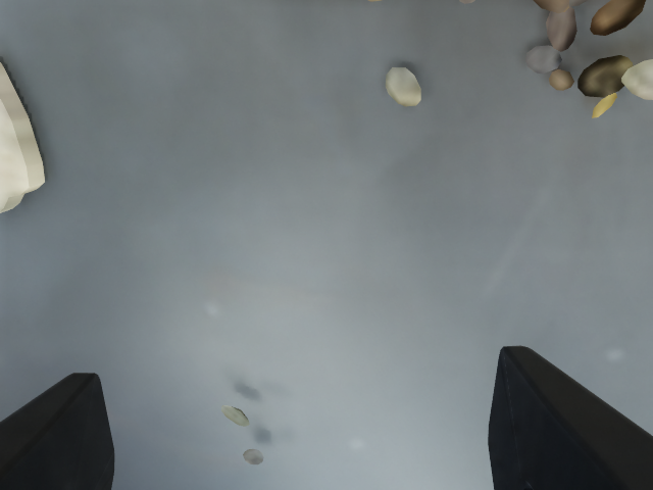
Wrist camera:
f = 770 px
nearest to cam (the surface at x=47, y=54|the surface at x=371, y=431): The surface at x=47, y=54.
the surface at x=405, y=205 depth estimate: 0.14 meters.
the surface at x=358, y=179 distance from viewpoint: 0.14 meters.
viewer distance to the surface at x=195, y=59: 0.13 meters.
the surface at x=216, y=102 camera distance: 0.13 meters.
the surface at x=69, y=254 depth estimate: 0.15 meters.
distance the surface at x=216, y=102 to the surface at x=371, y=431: 0.08 meters.
